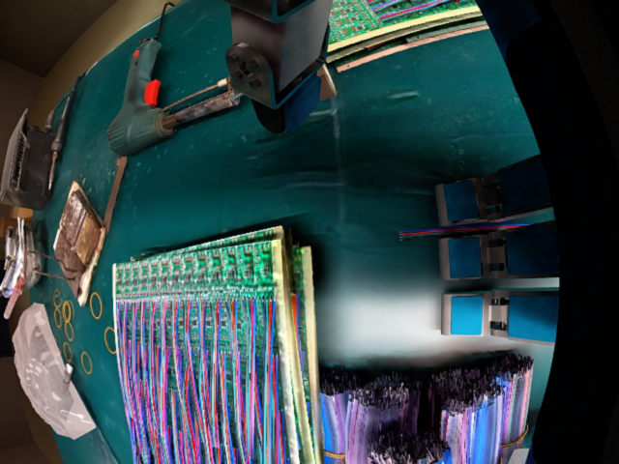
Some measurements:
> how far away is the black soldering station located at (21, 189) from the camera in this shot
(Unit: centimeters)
32.1
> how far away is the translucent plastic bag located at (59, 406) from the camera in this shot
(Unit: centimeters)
27.4
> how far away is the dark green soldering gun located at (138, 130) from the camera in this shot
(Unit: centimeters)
24.2
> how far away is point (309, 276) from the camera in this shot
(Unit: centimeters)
16.5
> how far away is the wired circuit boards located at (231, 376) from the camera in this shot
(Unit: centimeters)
15.3
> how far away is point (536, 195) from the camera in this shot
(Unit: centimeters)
10.7
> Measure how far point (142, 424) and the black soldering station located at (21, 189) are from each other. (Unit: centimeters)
45.8
